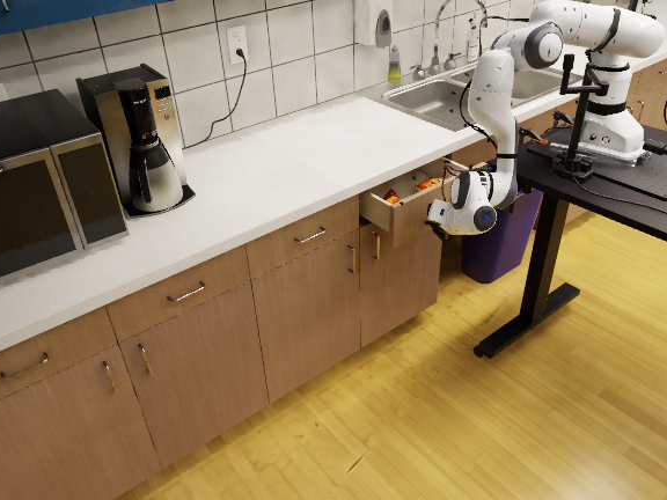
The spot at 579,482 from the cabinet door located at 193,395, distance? roughly 1.28 meters
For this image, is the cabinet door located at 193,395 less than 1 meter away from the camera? no
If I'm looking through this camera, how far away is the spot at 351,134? roughly 2.11 meters
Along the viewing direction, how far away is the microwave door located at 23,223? roughly 1.38 meters
